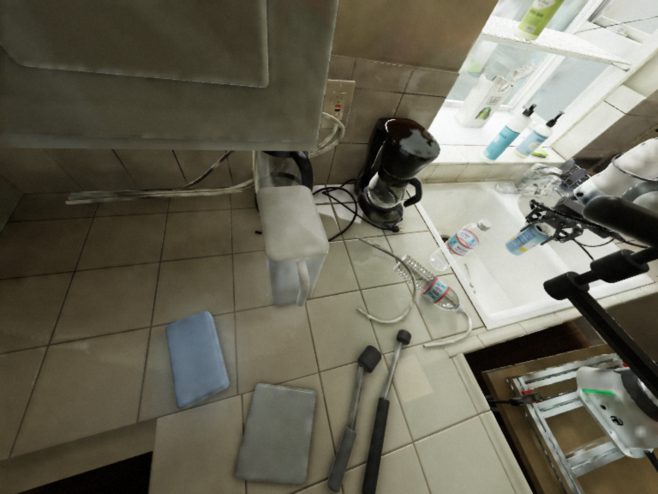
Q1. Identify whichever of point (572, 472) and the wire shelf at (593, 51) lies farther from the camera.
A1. wire shelf at (593, 51)

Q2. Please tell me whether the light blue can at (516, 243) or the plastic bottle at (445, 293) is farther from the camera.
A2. light blue can

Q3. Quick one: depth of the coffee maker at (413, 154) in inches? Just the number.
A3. 20.7

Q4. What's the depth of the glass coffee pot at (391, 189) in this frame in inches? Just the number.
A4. 25.7

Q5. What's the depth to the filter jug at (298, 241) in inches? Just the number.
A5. 14.3

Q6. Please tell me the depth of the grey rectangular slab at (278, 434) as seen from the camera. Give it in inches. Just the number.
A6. 15.6

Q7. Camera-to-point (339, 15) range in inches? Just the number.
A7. 17.1

